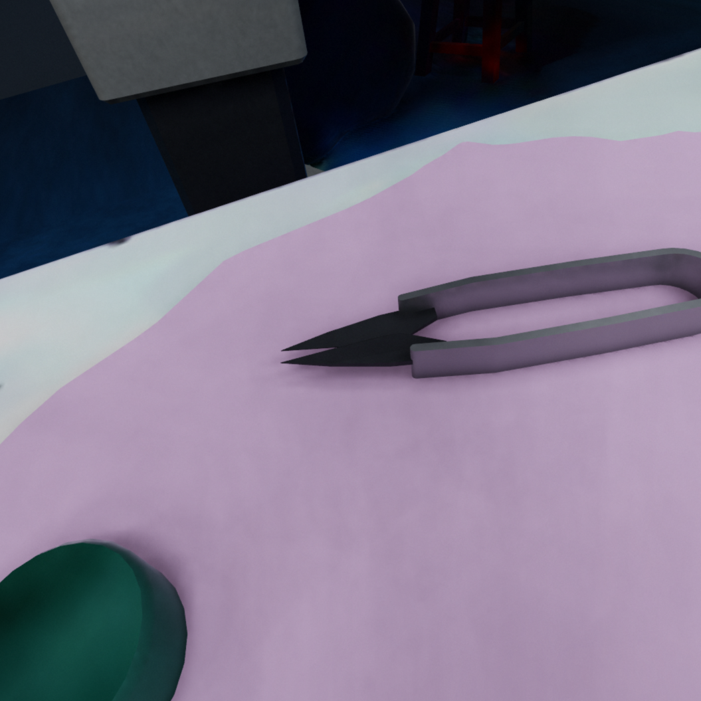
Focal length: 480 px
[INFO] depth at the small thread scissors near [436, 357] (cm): 11.0
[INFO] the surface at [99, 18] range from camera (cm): 33.0
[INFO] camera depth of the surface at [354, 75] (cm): 168.5
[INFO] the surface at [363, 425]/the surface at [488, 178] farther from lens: surface at [488, 178]
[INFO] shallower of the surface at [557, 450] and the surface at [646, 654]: surface at [646, 654]
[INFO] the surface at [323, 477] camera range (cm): 10.2
